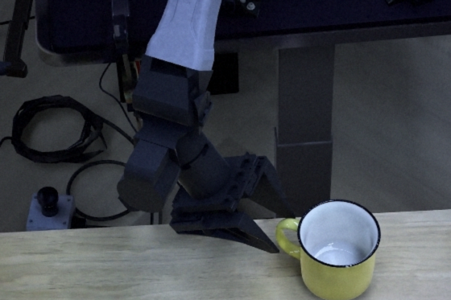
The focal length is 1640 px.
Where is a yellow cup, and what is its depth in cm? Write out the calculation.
Position in the image: (353, 237)
Endpoints: (314, 205), (359, 295)
Apparent size = √((359 - 314)² + (295 - 205)²) = 101 px
True size ≈ 11.8 cm
Distance = focal length × true size / apparent size = 1640 × 11.8 / 101 = 191.6 cm
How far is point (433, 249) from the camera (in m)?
1.969
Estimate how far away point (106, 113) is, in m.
3.008
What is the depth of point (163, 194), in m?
1.787
